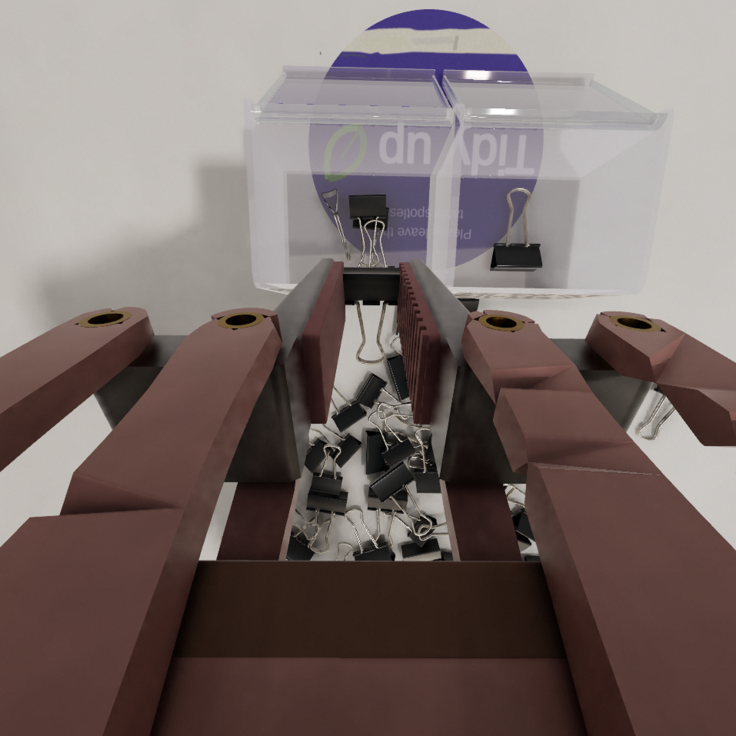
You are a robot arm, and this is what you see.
Q: Looking at this photo, would you say the spot at pixel (365,389) is nearer to the camera than the small black clip at (387,280)? True or false?
A: false
Q: For the spot at pixel (25,149) and the spot at pixel (491,457), whose distance to the camera is larger? Use a full sentence.
A: Measured from the camera, the farther of the spot at pixel (25,149) and the spot at pixel (491,457) is the spot at pixel (25,149).
Q: Depth-wise, the spot at pixel (431,303) or the spot at pixel (145,78): which comes first? Use a full sentence.
A: Comparing how far the spot at pixel (431,303) and the spot at pixel (145,78) are from the camera, the nearer is the spot at pixel (431,303).
Q: What's the distance from my viewpoint to the spot at pixel (694,178)? Use a full sentence.
A: From the lens, the spot at pixel (694,178) is about 7.2 in away.
